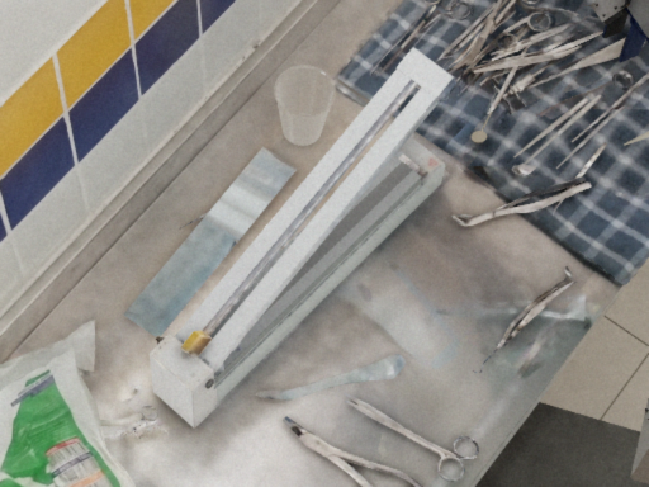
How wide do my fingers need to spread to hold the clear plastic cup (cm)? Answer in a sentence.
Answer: Width-wise, the clear plastic cup comes in at 7 cm.
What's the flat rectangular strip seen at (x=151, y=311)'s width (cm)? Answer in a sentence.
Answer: The flat rectangular strip seen at (x=151, y=311) is roughly 5 cm across.
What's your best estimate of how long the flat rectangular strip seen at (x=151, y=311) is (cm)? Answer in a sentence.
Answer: Physically, the flat rectangular strip seen at (x=151, y=311) is about 27 cm in length.
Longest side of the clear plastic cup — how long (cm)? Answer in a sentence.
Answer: Measured end to end, the clear plastic cup is approximately 10 cm.
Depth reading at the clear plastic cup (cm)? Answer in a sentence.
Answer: Seen from the camera, the clear plastic cup lies at a depth of 204 cm.
